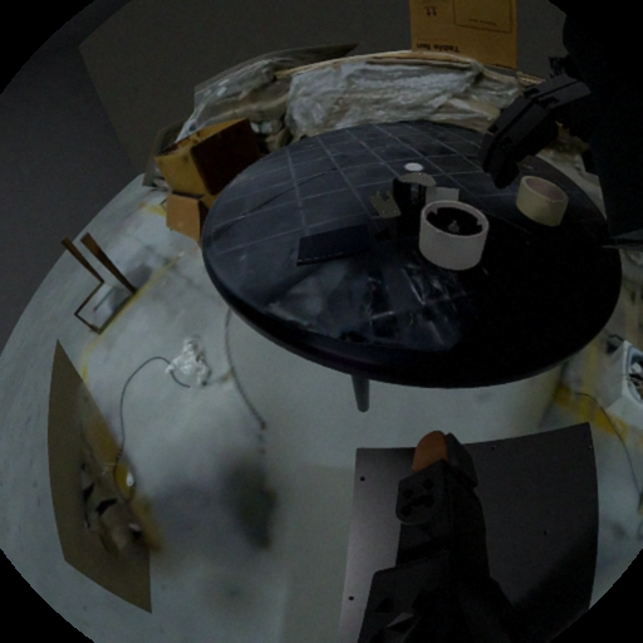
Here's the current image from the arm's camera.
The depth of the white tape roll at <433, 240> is 28.1 cm.
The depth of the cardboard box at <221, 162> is 111.3 cm.
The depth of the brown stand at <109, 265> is 134.4 cm.
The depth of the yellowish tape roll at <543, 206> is 30.5 cm.
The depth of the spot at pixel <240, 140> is 112.1 cm.
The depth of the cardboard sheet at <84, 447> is 95.0 cm.
